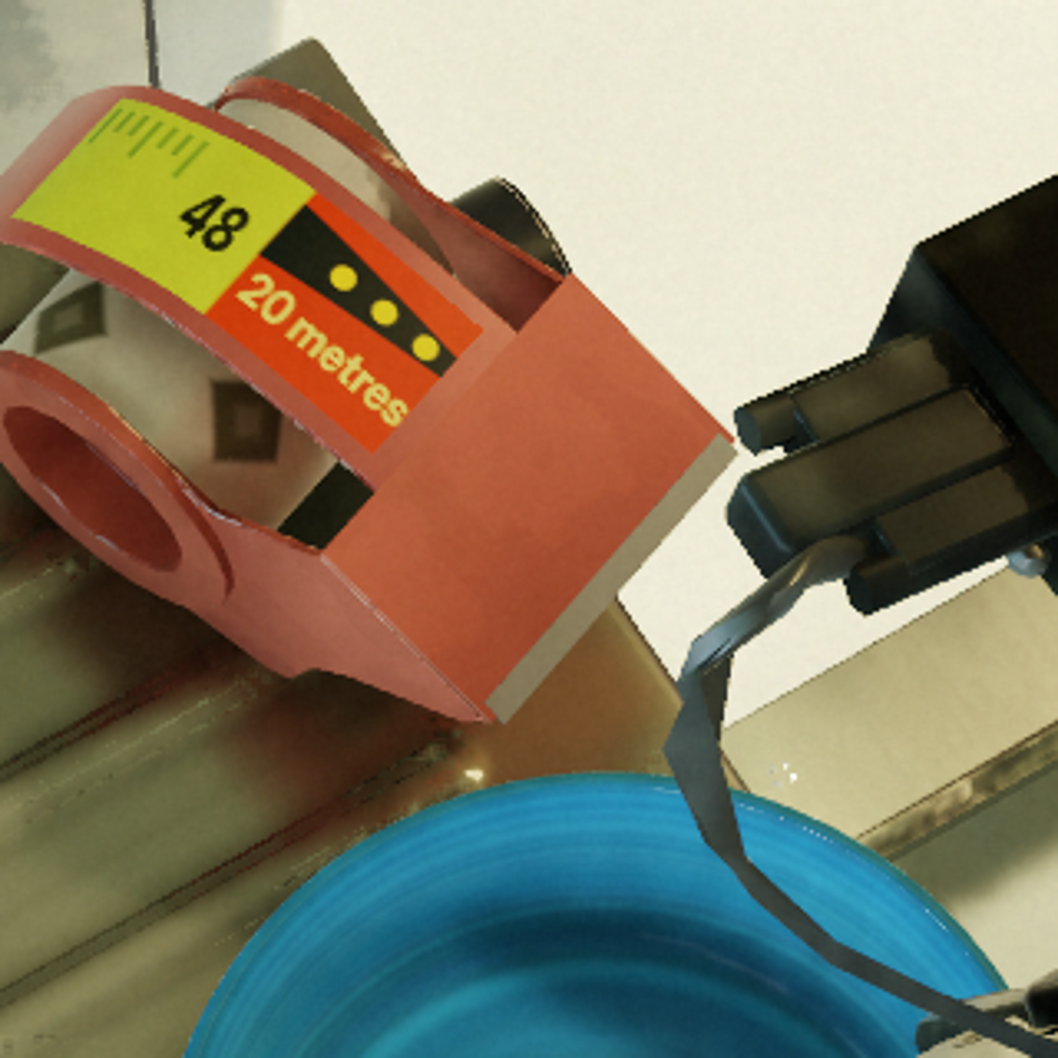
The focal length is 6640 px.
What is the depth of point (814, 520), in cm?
62.8
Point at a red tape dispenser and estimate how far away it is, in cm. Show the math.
Location: (395, 328)
Endpoints: (26, 149), (584, 632)
Size in pixels = √((584 - 26)² + (632 - 149)²) = 738 px
True size ≈ 10.4 cm
Depth = focal length · true size / size in pixels = 6640 · 10.4 / 738 = 93.6 cm
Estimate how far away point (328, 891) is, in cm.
86.5
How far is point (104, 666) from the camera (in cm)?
92.4
